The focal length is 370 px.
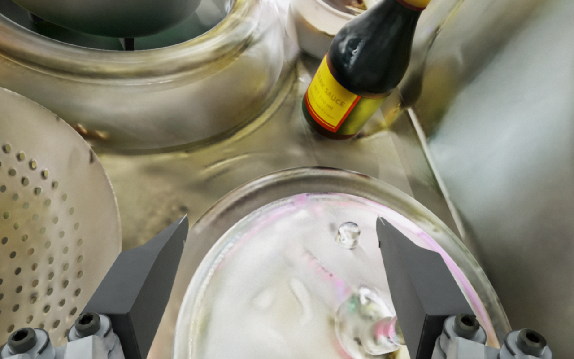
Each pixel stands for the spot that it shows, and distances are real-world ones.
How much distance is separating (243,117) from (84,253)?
0.262m

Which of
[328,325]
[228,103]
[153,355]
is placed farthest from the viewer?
[228,103]

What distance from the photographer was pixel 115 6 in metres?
0.358

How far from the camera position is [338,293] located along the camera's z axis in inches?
10.86

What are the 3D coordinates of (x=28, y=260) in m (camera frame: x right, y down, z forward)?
(-0.177, 0.056, 0.253)

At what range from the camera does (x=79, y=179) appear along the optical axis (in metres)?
0.250

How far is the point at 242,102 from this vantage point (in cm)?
43.3

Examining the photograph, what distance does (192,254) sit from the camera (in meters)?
0.285

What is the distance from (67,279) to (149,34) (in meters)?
0.282

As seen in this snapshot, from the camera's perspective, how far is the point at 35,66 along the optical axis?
337 mm

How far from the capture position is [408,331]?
10.7 centimetres

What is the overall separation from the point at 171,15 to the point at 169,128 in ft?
0.410

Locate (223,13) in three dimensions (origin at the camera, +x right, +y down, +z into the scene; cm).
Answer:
(-8.9, -23.3, 51.9)

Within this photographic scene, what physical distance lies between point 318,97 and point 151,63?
189mm

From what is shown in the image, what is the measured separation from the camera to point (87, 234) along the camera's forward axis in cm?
23.6

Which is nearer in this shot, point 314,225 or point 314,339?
point 314,339

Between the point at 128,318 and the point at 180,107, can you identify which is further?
the point at 180,107
